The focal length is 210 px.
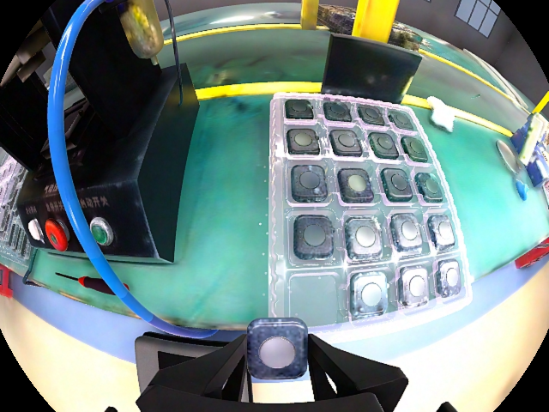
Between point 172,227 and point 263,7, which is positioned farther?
point 263,7

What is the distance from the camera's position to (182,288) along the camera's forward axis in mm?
182

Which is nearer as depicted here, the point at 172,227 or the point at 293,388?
the point at 172,227

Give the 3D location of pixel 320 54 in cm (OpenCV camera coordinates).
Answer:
(11.0, -36.2, 39.5)

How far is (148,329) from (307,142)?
3.552ft

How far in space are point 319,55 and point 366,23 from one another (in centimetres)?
23.4

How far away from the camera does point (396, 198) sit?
21.0 cm

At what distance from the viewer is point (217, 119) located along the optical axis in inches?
10.90

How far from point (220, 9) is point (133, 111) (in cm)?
99.4

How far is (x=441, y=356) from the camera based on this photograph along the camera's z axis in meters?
0.65

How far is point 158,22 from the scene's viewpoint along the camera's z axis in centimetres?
10.0

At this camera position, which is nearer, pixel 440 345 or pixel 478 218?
pixel 478 218

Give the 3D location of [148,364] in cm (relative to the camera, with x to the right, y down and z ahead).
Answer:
(-49.1, 61.8, 53.4)

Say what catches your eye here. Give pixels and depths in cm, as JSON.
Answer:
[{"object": "watch case", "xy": [280, 348], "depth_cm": 10.5}, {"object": "red stop button", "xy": [51, 227], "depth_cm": 12.5}, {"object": "black rectangular block", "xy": [357, 62], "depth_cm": 22.5}, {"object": "blue hose", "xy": [58, 140], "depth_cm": 5.6}]

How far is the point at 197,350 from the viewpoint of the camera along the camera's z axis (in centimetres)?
58.8

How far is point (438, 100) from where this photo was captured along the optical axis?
0.30 metres

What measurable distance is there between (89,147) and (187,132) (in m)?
0.12

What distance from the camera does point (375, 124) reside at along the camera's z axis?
0.858ft
